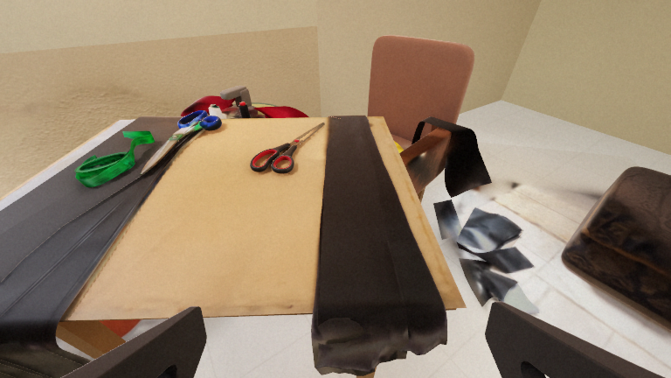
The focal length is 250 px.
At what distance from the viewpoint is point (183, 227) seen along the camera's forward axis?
1.165 feet

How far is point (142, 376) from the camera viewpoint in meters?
0.055

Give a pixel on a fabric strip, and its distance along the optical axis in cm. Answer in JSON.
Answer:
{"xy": [363, 268], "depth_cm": 30.0}

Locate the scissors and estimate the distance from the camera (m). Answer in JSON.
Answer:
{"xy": [294, 143], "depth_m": 0.524}

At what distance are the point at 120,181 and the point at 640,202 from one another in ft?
6.501

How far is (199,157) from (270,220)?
9.66 inches

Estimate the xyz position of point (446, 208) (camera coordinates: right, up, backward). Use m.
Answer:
(0.741, -0.132, -1.696)

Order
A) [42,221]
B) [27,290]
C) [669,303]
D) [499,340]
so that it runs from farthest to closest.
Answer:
[669,303] > [42,221] > [27,290] > [499,340]

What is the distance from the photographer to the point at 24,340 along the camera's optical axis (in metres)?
0.248

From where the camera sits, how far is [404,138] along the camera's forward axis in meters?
1.387

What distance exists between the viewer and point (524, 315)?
66 millimetres

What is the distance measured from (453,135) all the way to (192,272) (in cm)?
105.2

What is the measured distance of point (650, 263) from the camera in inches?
41.67

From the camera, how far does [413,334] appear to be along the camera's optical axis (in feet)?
0.869

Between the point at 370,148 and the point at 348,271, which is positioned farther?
the point at 370,148

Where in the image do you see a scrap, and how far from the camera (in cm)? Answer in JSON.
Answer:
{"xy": [485, 276], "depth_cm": 127.8}

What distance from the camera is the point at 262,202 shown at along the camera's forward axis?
395mm

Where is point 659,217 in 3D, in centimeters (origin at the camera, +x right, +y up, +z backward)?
(145.1, -12.7, -113.4)

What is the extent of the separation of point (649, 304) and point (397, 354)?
1.596 m

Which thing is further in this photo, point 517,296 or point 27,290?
point 517,296
